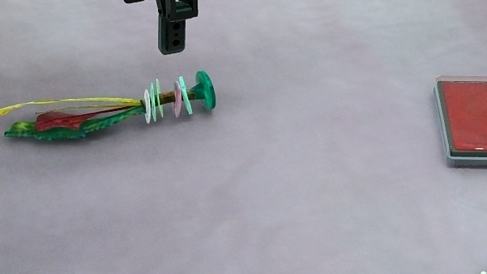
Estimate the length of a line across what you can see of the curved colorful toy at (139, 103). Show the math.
True size ≈ 18.9 cm
Opposite edges: (9, 128), (214, 90)
Size in pixels = √((214 - 9)² + (128 - 90)²) = 208 px
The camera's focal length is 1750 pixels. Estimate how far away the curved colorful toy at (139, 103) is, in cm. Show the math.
Depth = focal length × true size / size in pixels = 1750 × 18.9 / 208 = 159.0 cm
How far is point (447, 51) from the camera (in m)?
1.74
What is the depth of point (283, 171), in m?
1.55
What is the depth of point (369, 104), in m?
1.65
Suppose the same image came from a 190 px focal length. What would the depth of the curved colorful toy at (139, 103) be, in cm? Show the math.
Depth = focal length × true size / size in pixels = 190 × 18.9 / 208 = 17.3 cm
